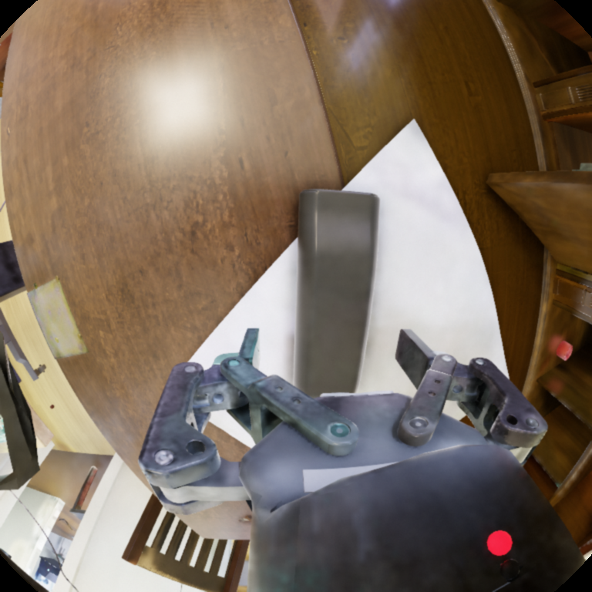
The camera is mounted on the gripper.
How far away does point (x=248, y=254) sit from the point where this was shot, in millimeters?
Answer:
It's 189 millimeters away.
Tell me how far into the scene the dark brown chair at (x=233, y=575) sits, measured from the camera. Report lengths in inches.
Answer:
17.6 inches.
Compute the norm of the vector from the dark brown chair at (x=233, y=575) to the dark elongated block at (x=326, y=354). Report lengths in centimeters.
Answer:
I'd say 80.3 centimeters.
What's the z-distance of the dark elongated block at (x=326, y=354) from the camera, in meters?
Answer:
The camera is 0.186 meters from the dark elongated block at (x=326, y=354).
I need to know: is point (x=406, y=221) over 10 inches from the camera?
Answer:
no
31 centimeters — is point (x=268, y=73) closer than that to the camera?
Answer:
yes
